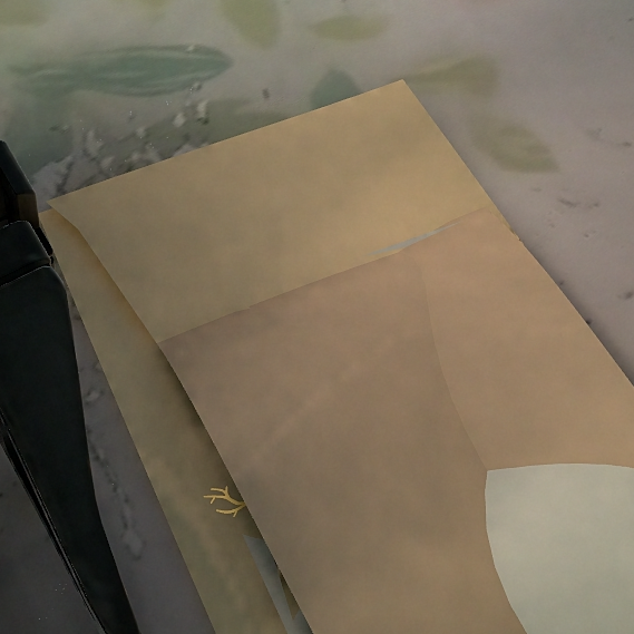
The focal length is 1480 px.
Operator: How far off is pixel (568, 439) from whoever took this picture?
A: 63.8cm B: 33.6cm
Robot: B
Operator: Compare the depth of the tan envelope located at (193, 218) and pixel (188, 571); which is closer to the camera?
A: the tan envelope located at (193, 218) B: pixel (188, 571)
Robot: B
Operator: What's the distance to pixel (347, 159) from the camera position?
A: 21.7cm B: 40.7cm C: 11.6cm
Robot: B
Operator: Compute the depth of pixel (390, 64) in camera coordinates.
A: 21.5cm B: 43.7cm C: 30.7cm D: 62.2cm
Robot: B
